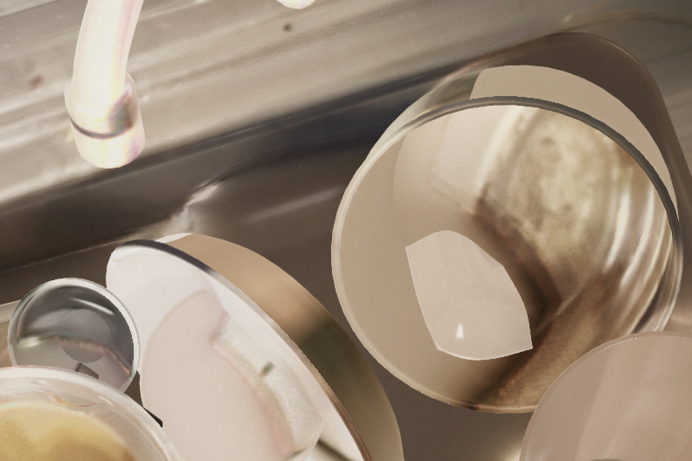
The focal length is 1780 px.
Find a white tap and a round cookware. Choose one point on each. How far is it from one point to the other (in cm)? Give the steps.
White tap: pixel (104, 60), depth ≈ 56.5 cm
Round cookware: pixel (255, 443), depth ≈ 94.5 cm
Difference across the image ≈ 16.3 cm
Depth difference = 94.5 - 56.5 = 38.0 cm
Total distance = sqrt(difference across the image^2 + depth difference^2) = sqrt(16.3^2 + 38.0^2) = 41.3 cm
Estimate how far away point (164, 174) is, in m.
0.947
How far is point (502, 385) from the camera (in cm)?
94.3
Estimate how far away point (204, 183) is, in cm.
98.6
